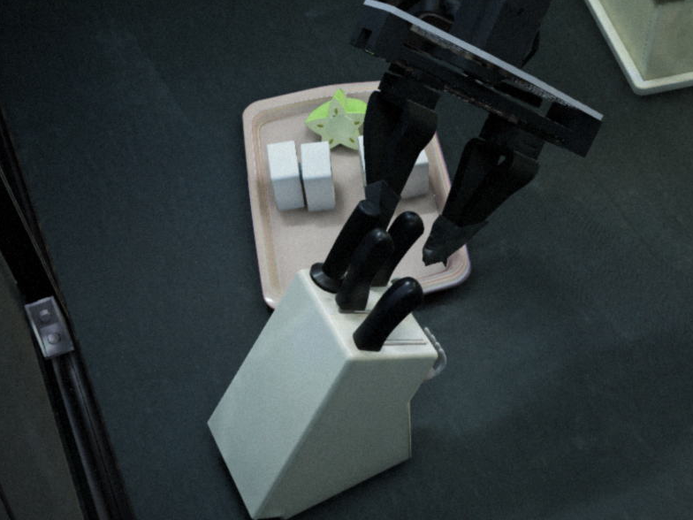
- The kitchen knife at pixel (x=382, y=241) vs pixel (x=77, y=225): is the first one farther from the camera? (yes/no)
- no
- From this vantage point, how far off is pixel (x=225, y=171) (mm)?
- 847 mm
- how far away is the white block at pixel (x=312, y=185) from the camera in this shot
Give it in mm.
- 787 mm
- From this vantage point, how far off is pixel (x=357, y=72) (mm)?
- 908 mm
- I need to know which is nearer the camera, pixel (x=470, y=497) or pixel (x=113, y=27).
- pixel (x=470, y=497)
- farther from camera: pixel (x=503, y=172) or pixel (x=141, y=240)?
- pixel (x=141, y=240)
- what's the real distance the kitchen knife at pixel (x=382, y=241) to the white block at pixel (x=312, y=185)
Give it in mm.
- 230 mm
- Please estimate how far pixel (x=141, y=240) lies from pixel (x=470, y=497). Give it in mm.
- 320 mm
